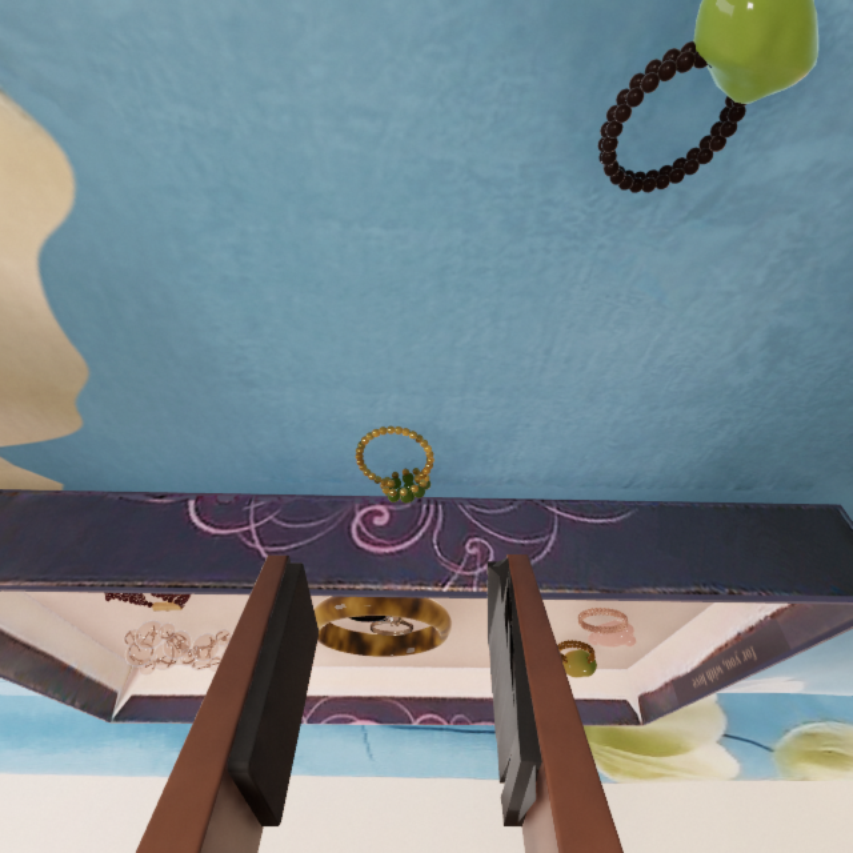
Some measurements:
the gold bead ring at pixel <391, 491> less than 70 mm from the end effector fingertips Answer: yes
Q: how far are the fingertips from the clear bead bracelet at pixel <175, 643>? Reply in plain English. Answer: 171 mm, roughly.
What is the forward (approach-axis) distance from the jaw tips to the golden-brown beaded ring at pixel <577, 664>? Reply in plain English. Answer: Looks like 68 mm.
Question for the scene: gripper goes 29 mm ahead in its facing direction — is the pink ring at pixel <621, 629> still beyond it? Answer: yes
